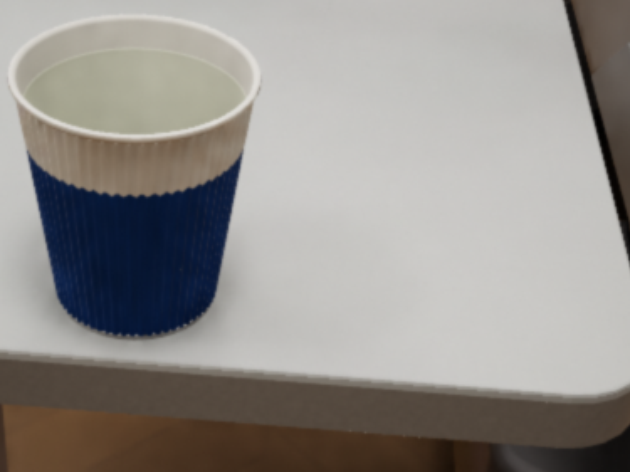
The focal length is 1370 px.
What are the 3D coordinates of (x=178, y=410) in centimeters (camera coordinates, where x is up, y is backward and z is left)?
(-5.8, -45.5, 4.5)

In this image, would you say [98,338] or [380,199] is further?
[380,199]

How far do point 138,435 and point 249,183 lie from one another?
883mm

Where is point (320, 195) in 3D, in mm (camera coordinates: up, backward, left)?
(15, -527, -2)

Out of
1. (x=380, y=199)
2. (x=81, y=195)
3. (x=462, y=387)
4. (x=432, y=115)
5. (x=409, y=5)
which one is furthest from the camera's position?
(x=409, y=5)

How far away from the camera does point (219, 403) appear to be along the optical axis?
1.485ft

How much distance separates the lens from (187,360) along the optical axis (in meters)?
0.45

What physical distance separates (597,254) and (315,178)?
112 mm

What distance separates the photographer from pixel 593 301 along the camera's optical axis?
0.48 m

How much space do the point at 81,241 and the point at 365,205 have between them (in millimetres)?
136

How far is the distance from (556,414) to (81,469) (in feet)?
3.10

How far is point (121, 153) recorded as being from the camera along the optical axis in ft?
1.30

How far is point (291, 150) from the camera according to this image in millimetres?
552

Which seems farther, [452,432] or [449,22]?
[449,22]

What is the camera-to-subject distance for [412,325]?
467 mm

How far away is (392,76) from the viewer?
0.61 m

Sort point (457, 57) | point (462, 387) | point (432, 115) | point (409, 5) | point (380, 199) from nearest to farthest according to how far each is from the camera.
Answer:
point (462, 387), point (380, 199), point (432, 115), point (457, 57), point (409, 5)

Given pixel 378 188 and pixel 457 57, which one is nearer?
pixel 378 188

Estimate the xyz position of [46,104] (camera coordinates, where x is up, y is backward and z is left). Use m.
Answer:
(0.043, -0.444, 0.087)

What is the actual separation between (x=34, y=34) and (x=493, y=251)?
24.1cm

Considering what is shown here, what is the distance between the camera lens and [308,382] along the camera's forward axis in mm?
446

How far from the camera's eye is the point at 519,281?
492mm

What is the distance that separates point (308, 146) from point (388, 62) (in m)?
0.08
